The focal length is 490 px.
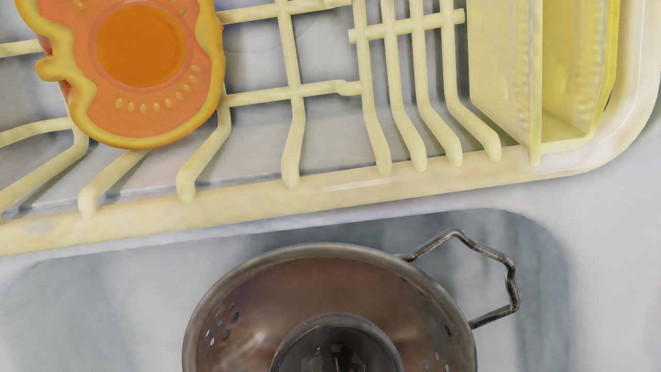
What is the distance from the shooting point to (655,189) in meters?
0.119

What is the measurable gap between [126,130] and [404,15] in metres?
0.092

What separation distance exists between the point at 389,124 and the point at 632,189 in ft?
0.218

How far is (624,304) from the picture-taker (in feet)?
0.430

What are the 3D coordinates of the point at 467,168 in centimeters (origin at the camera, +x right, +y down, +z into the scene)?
(3.1, -0.4, 11.2)

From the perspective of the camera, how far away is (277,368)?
124mm

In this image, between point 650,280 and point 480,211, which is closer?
point 650,280

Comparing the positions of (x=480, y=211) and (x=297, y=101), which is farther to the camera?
(x=480, y=211)

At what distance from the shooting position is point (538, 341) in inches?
7.00

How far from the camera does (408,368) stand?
0.192 meters

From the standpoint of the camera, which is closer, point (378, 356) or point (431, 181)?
point (431, 181)

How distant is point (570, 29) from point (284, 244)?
0.411 ft

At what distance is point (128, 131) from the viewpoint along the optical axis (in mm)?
140

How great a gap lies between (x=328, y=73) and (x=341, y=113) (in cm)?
1.4

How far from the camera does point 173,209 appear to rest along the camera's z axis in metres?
0.117

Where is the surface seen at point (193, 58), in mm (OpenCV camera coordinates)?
(-38, -35, 136)

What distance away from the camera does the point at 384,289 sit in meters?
0.185
